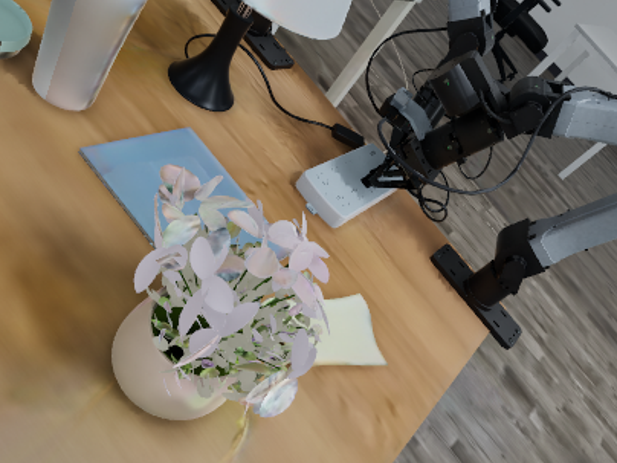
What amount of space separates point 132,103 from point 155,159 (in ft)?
0.336

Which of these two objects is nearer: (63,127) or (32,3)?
(63,127)

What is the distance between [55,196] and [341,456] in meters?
0.407

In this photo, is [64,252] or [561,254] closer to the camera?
[64,252]

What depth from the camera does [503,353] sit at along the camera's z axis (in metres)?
2.229

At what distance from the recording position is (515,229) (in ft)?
2.787

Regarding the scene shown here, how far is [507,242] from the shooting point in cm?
83.5

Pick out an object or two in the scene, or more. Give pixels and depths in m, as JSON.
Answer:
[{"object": "white power strip", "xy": [335, 187], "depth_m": 0.844}, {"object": "drink container", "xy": [72, 71], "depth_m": 0.648}]

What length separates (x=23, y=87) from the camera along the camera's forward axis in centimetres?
67.9

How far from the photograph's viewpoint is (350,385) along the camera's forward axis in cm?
66.7

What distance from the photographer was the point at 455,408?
6.170 ft

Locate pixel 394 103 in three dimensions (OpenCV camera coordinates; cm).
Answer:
(12.7, -18.2, 80.0)

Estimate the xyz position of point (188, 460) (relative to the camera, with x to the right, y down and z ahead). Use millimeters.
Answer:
(-106, 208, 513)

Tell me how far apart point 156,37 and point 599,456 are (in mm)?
2269

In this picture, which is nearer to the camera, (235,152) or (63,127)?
(63,127)

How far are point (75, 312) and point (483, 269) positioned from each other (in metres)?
0.610

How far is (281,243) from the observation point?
1.578 feet

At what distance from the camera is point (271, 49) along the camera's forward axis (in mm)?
1027
